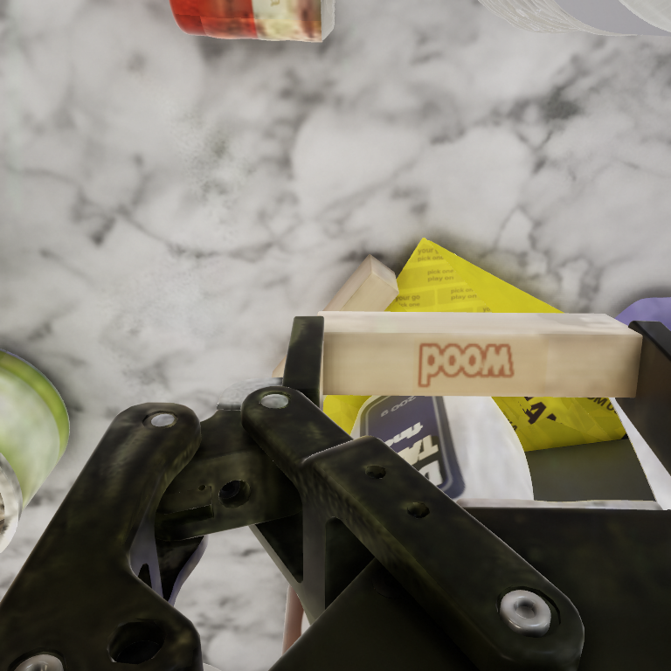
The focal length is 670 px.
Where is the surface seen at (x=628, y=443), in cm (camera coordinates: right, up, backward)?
(14.4, -5.3, -33.1)

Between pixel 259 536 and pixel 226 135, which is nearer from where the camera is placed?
pixel 259 536

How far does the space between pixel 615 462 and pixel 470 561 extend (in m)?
0.27

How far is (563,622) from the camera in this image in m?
0.07

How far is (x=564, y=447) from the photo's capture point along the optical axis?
33.6 centimetres

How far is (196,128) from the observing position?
10.83 inches

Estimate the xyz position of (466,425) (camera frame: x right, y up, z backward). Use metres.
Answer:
(0.049, -0.034, -0.254)

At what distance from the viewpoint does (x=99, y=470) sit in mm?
97

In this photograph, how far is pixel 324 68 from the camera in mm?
265

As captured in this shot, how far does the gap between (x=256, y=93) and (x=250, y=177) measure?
34 mm

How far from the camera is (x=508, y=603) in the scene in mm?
70

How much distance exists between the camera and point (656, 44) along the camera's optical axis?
26.1cm

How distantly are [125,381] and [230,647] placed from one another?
185 millimetres

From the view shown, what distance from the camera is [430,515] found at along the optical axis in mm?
83

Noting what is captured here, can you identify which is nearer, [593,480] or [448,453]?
[448,453]

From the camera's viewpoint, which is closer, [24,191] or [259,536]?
[259,536]

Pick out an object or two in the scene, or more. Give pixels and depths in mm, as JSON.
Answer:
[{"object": "wooden block", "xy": [397, 356], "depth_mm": 151}, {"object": "yellow leaflet", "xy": [498, 297], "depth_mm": 299}]

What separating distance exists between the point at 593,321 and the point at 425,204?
0.14 meters
